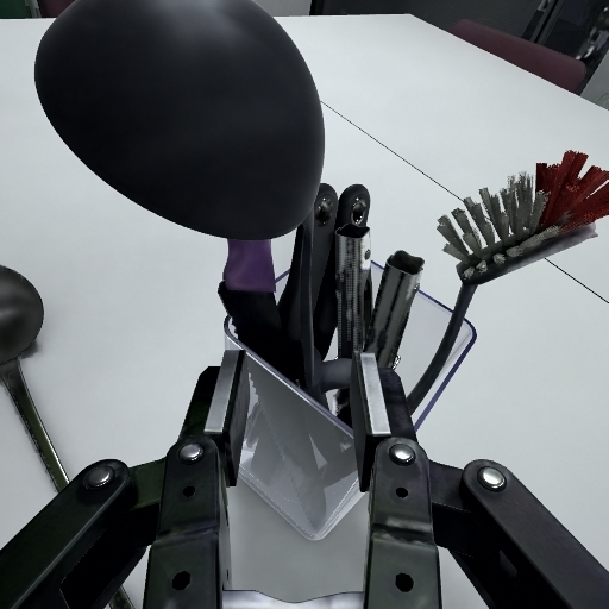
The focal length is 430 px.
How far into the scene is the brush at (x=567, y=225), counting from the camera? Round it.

7 inches

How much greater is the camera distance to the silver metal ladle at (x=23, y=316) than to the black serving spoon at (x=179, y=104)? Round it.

11 inches

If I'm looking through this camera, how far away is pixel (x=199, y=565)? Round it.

3 inches

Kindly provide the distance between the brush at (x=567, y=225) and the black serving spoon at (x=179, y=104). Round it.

6 inches

